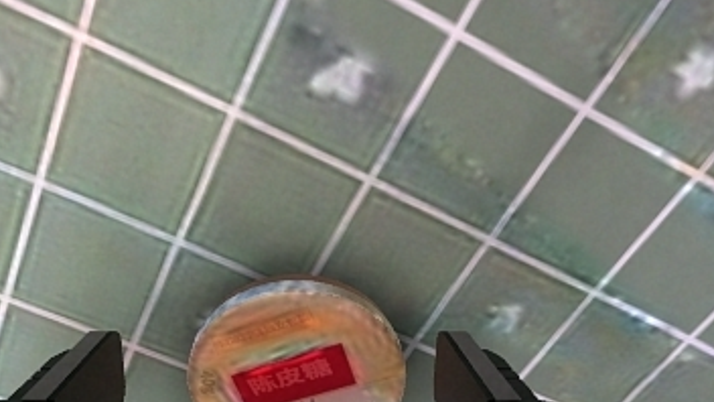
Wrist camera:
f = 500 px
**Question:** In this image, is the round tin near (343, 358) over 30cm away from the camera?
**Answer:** No.

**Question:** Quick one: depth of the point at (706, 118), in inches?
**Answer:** Estimated at 6.9in.

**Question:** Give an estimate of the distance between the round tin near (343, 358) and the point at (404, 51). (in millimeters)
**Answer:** About 103mm.

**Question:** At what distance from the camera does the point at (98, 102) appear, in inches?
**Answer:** Around 5.9in.

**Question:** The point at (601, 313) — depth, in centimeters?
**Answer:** About 19.8cm from the camera.

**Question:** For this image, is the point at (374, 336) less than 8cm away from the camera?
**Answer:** No.

